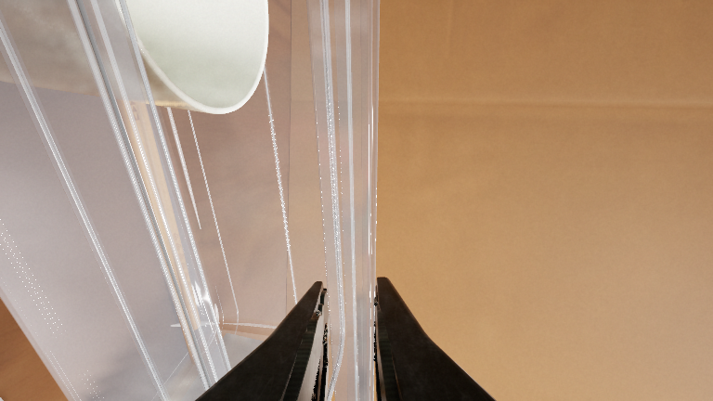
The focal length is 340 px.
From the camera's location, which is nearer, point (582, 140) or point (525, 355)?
point (582, 140)

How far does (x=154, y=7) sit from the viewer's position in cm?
13.5

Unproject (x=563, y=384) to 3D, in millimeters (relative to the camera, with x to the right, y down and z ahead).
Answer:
(219, 195, 358)

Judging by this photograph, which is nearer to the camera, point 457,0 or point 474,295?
point 457,0

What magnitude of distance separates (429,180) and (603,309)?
8.52 inches

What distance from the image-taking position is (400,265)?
0.379 meters

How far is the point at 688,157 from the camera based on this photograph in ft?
1.007

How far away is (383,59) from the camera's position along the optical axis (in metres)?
0.353

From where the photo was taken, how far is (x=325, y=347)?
8.3 cm

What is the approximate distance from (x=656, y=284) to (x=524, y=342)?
136 millimetres

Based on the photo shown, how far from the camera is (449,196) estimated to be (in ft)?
1.173

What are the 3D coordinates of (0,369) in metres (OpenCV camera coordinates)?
(-0.136, 0.065, 0.129)

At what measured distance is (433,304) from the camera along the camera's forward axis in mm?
377

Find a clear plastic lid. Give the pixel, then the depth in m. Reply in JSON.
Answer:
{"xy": [356, 200], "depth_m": 0.066}

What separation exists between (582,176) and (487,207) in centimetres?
9.1

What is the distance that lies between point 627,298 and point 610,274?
29 mm

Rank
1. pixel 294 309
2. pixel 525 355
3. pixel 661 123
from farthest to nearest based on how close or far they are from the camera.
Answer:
pixel 525 355 → pixel 661 123 → pixel 294 309

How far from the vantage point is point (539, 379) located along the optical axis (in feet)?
1.189
